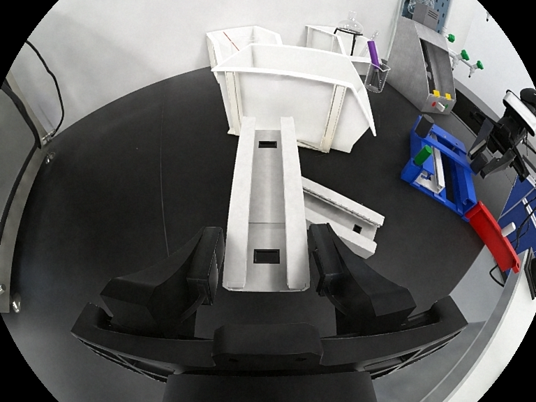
farther target (the clear glass flask at 355,26, the green cylinder) - The clear glass flask.
the white channel at 274,184 grip opening - 4.8 cm.
farther target (the white bin at 311,86, the white channel at 274,184) - The white bin.
